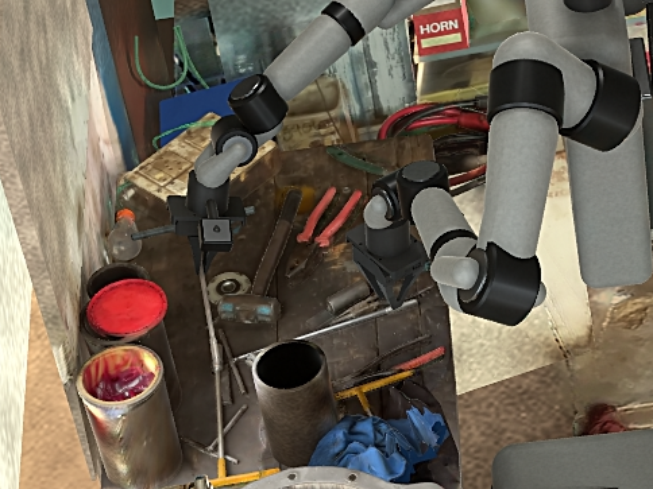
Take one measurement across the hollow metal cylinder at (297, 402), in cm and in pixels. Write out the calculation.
True size ≈ 9.5 cm
Endpoints: (260, 410), (333, 395)
Size in the image = sqrt((333 - 260)^2 + (410 - 395)^2) = 75 px
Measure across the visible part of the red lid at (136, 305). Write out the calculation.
True size ≈ 10.5 cm
Endpoints: (88, 321), (165, 296)
Size in the image = sqrt((165 - 88)^2 + (321 - 296)^2) = 81 px
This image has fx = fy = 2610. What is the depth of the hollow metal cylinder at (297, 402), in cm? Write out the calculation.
Distance from the camera = focal length * true size / size in the image = 2610 * 9.5 / 75 = 330.6 cm
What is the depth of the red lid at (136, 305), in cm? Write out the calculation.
Distance from the camera = focal length * true size / size in the image = 2610 * 10.5 / 81 = 338.3 cm
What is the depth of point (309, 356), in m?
3.321
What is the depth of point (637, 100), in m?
3.028
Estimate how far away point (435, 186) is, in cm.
315.3
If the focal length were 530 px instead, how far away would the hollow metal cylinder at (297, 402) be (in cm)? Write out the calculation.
Distance from the camera = focal length * true size / size in the image = 530 * 9.5 / 75 = 67.1 cm
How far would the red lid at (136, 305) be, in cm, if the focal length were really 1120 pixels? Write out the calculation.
Distance from the camera = focal length * true size / size in the image = 1120 * 10.5 / 81 = 145.2 cm
